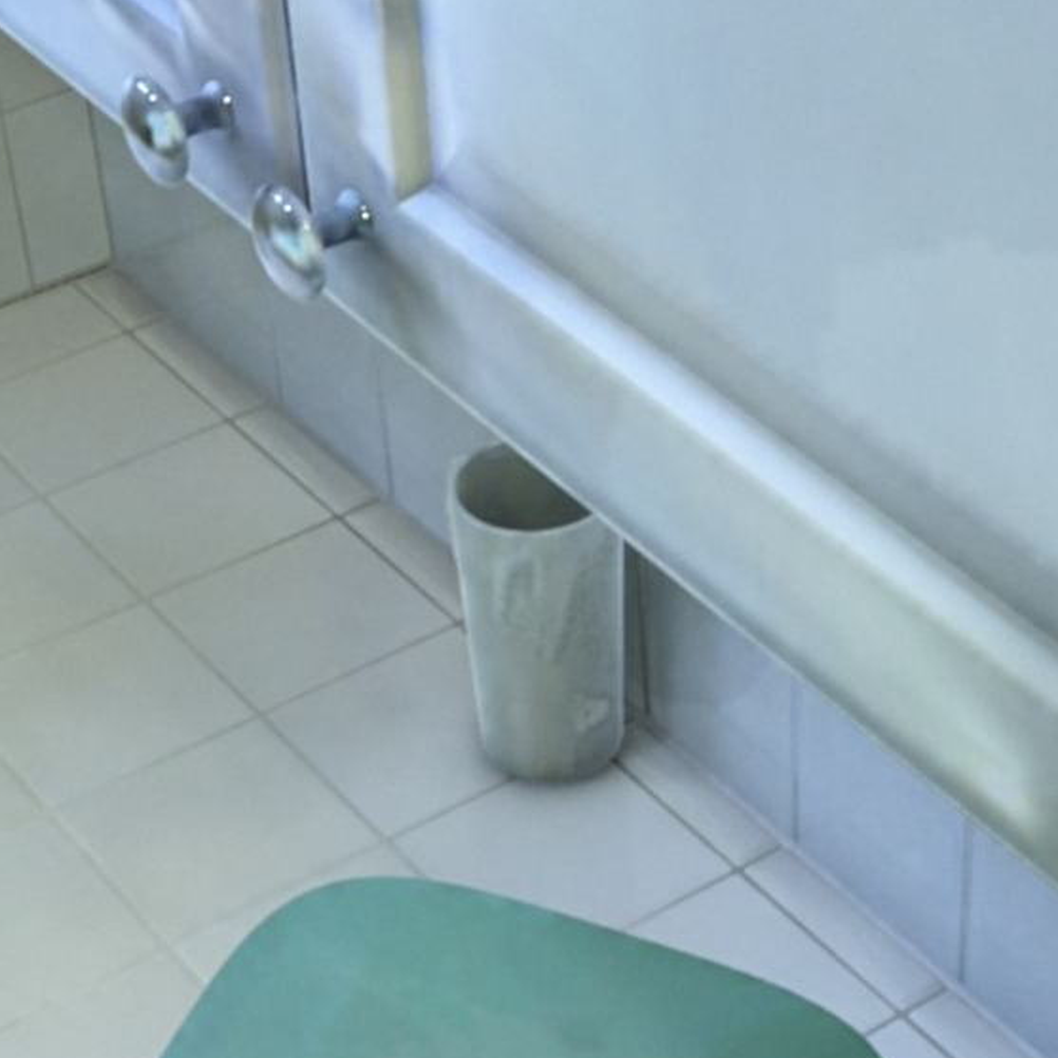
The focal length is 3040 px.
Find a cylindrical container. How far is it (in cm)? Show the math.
Pixel: (565, 585)
Opposite edges: (465, 620), (622, 595)
Apparent size = √((622 − 465)² + (620 − 595)²) = 159 px
True size ≈ 7.1 cm
Distance from the camera = focal length × true size ÷ apparent size = 3040 × 7.1 ÷ 159 = 135.7 cm
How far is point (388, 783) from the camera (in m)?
1.398
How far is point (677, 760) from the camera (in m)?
1.402
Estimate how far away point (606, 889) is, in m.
1.337
